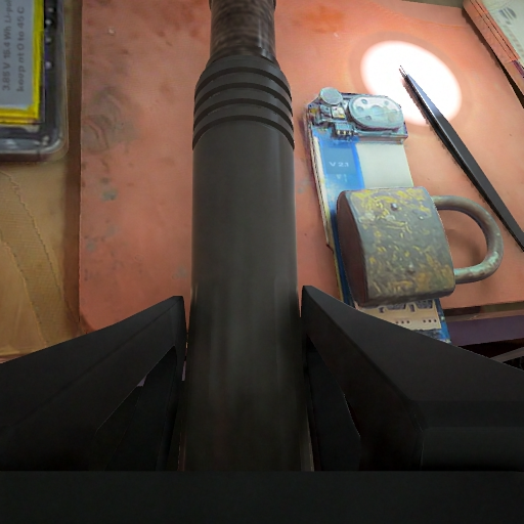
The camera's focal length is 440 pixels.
* **offset from gripper axis to the dark grey tweezers at x=469, y=166 (cm; count right and down as positive):** 11.1, -0.8
* **TCP lateral offset to the weathered padlock at x=394, y=226 (cm; use signs: + is right):** 5.9
* **distance from camera to the weathered padlock at x=394, y=226 (cm):** 17.8
* **the dark grey tweezers at x=469, y=166 distance along gripper axis (cm):** 12.2
